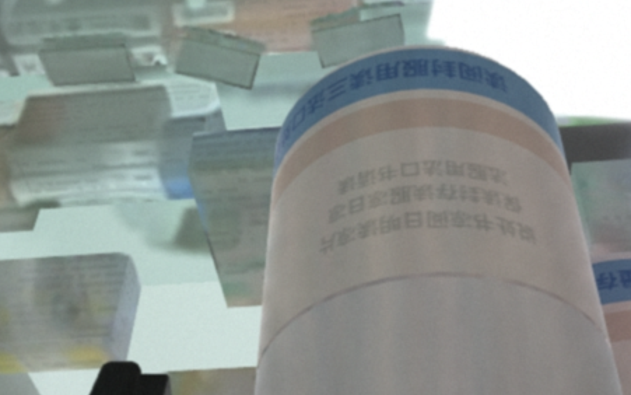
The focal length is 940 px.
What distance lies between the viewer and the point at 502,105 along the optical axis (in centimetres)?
11.4

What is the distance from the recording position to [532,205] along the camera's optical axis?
0.103m

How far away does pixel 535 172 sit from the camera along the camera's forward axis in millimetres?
107

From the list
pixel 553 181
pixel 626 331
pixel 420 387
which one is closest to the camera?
pixel 420 387

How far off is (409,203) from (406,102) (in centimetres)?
1.7

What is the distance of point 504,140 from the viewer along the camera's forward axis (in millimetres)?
109

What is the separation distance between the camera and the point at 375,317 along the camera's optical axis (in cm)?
9.0

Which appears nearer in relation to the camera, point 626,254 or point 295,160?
point 295,160

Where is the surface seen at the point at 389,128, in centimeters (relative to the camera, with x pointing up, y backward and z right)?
(0.8, -10.9, 0.9)

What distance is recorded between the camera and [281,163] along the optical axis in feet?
0.398

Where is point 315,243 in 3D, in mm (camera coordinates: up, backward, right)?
(-5, -102, 0)

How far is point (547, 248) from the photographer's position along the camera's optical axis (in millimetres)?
99

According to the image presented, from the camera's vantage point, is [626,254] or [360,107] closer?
[360,107]

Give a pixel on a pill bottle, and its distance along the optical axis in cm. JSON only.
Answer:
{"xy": [484, 164], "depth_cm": 10.4}

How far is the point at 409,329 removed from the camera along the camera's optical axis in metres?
0.088

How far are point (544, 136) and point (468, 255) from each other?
0.029m

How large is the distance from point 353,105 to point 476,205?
2.3cm
